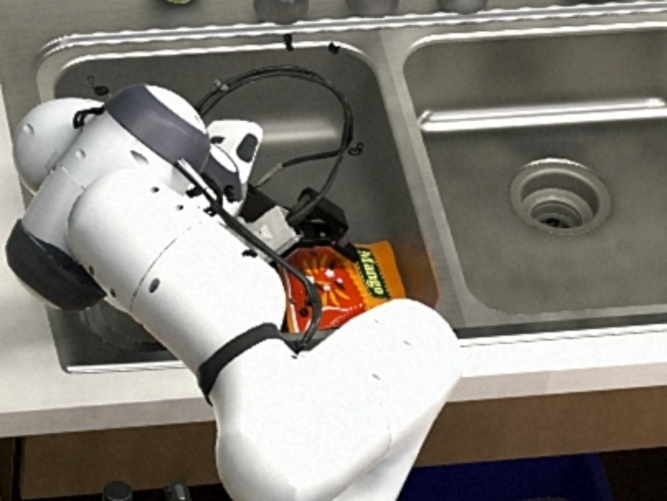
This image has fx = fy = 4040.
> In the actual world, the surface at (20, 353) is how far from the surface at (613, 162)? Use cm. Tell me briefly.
Measured point to point, the surface at (20, 353) and the surface at (613, 162) are 80 cm apart.
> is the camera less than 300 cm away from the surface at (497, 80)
no
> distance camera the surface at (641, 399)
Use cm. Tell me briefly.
The distance between the lens and the surface at (641, 399) is 415 cm.
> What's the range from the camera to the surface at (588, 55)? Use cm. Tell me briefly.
The range from the camera to the surface at (588, 55) is 444 cm.
